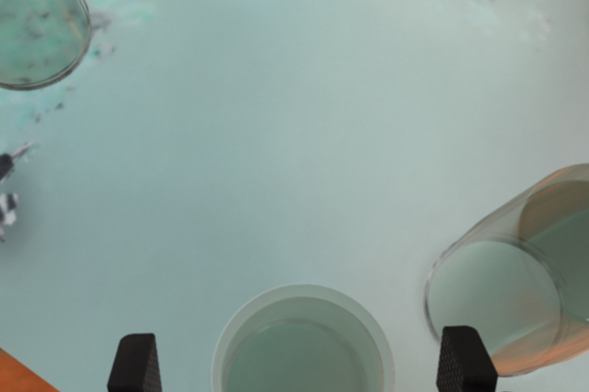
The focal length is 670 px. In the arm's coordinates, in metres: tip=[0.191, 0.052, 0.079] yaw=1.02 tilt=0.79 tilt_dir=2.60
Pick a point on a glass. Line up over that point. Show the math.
Glass: at (284, 370)
Where the gripper would land: (297, 372)
Offset right in the picture ≈ -0.004 m
Offset up in the picture ≈ 0.001 m
Picture right, in the arm's axes = (cos(yaw), sin(yaw)) = (cos(1.02), sin(1.02)) = (0.523, 0.852)
Picture up, in the arm's axes = (-sin(yaw), cos(yaw)) = (-0.852, 0.523)
Move = offset right × picture right + offset up × picture up = -0.004 × (0.523, 0.852) + 0.001 × (-0.852, 0.523) = (-0.003, -0.003) m
New position = tip + move = (0.191, 0.052) + (-0.003, -0.003) = (0.188, 0.049) m
Length of the move = √((-0.003)² + (-0.003)²) = 0.004 m
Lined up before the move (within 0.02 m)? 0.004 < 0.02, so yes
